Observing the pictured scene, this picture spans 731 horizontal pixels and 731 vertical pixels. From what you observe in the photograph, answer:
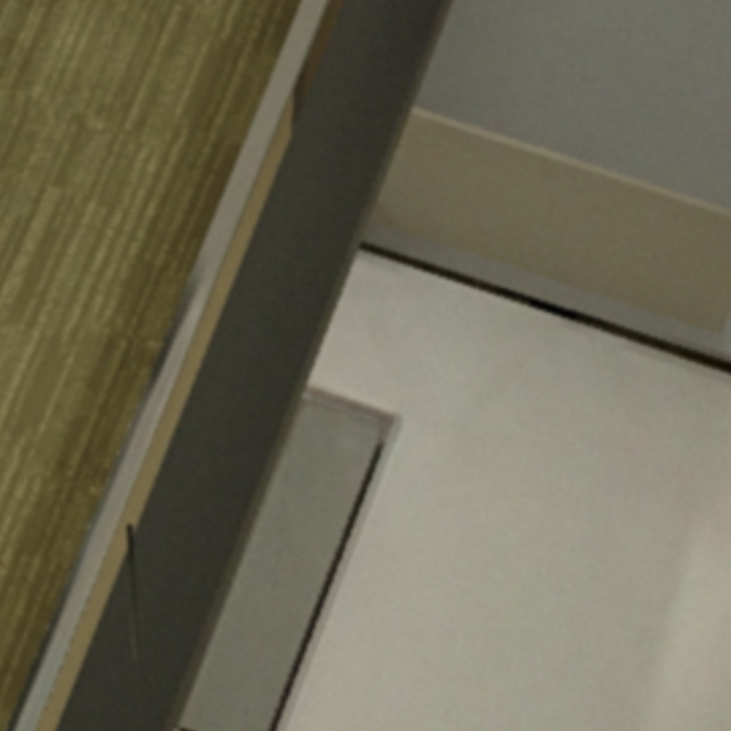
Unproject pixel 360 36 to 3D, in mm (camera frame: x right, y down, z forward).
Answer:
(-4, -247, 2718)

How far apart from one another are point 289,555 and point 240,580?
0.069 metres

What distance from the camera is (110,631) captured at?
2.523 metres

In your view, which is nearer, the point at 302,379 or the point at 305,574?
the point at 302,379

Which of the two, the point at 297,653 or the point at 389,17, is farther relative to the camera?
the point at 297,653

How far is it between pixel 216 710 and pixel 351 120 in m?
1.862

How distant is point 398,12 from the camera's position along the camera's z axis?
8.950 feet

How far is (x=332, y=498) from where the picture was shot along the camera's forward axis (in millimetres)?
4559

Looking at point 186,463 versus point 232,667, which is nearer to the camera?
point 186,463

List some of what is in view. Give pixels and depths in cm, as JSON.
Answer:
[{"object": "grey cable hatch", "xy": [381, 417], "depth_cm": 460.7}]

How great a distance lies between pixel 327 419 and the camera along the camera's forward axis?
4601 mm

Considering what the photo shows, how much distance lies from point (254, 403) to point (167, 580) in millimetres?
148

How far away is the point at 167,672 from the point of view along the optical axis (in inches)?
98.92

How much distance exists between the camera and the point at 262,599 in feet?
14.770

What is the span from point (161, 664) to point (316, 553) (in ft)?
6.614

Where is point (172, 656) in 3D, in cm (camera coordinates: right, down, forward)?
(-13.4, 20.2, 251.8)

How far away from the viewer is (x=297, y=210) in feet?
8.722

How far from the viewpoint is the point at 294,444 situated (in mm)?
4586
